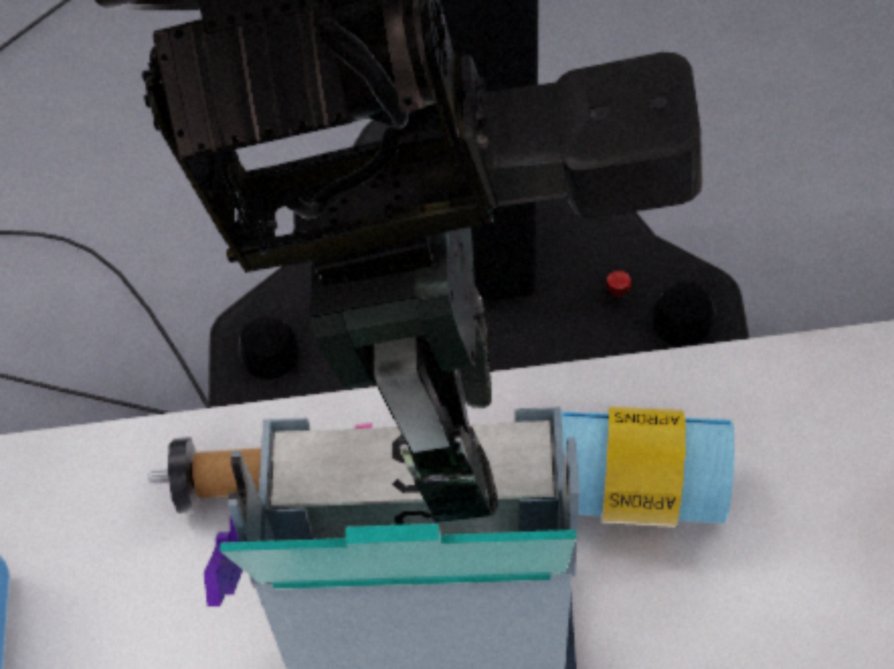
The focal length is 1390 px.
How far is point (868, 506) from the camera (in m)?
0.926
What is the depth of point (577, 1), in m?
2.272
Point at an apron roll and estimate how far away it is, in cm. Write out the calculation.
Pixel: (700, 502)
Endpoints: (703, 523), (712, 418)
Size in the image = sqrt((712 - 703)**2 + (523 - 418)**2) = 105 px
Physical size ~ 6.7 cm
Distance = focal length * physical size / size in the image = 1390 * 6.7 / 105 = 88.7 cm
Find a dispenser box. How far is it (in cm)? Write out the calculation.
Pixel: (397, 613)
Endpoints: (263, 607), (572, 599)
Size in the image = sqrt((572 - 263)**2 + (607 - 599)**2) = 309 px
Physical size ~ 15.1 cm
Distance = focal length * physical size / size in the image = 1390 * 15.1 / 309 = 67.9 cm
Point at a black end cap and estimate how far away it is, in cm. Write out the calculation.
Pixel: (181, 496)
Endpoints: (170, 442), (175, 507)
Size in the image = sqrt((175 - 170)**2 + (507 - 442)**2) = 65 px
Physical size ~ 4.3 cm
Distance = focal length * physical size / size in the image = 1390 * 4.3 / 65 = 92.0 cm
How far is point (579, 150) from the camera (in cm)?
48.0
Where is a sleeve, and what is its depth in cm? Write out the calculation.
Pixel: (652, 449)
Endpoints: (640, 525), (648, 408)
Size in the image = sqrt((648 - 640)**2 + (525 - 408)**2) = 117 px
Physical size ~ 7.5 cm
Distance = focal length * physical size / size in the image = 1390 * 7.5 / 117 = 89.1 cm
